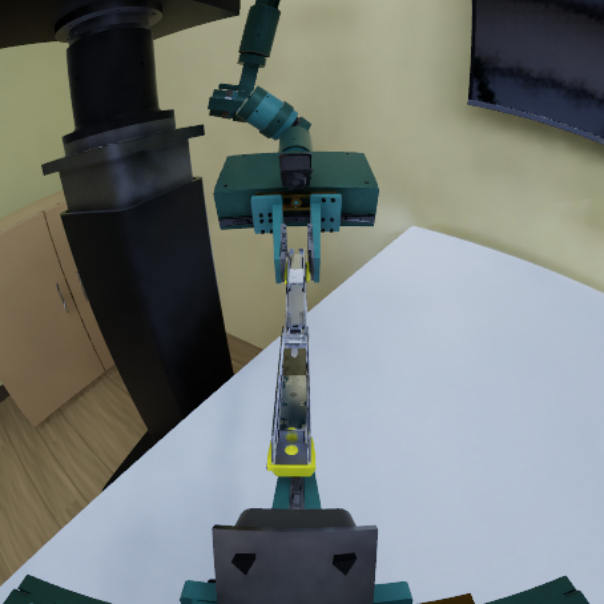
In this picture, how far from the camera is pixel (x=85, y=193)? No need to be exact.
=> It's about 12 inches away.
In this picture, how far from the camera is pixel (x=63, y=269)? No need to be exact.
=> It's about 44 inches away.
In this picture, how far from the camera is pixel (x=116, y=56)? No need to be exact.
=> It's about 10 inches away.
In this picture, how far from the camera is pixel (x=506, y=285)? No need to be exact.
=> It's about 25 inches away.
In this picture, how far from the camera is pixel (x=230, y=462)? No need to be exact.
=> It's about 12 inches away.
